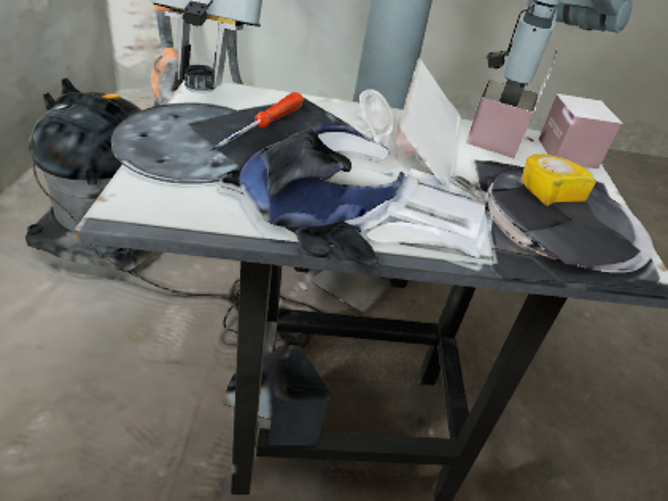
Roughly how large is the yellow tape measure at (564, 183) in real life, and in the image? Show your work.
Physical size ≈ 10.1 cm
Edge pixels: (523, 173), (591, 190)
Size in the image = √((591 − 523)² + (190 − 173)²) = 70 px
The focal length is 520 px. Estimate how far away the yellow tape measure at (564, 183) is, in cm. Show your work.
Distance from the camera = focal length × physical size ÷ size in the image = 520 × 10.1 ÷ 70 = 75.0 cm
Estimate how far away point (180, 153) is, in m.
0.716
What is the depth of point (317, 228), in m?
0.631
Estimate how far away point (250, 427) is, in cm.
93.8
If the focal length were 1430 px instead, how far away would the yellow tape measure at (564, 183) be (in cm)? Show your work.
Distance from the camera = focal length × physical size ÷ size in the image = 1430 × 10.1 ÷ 70 = 206.3 cm
